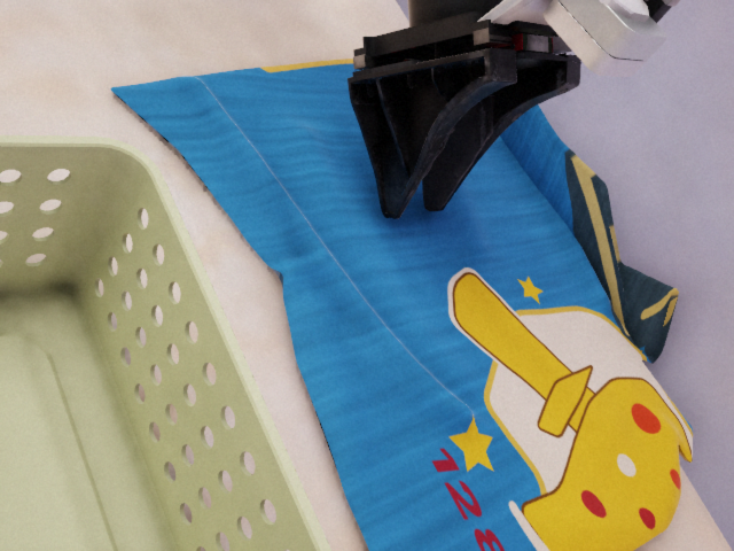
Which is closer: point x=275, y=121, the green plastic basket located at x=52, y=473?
the green plastic basket located at x=52, y=473

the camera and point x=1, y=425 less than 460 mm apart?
yes

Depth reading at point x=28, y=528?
220 mm

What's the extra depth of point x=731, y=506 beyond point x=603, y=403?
64 mm

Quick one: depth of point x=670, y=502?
397 mm

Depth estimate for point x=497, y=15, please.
318 mm

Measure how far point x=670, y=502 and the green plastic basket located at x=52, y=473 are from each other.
338 mm

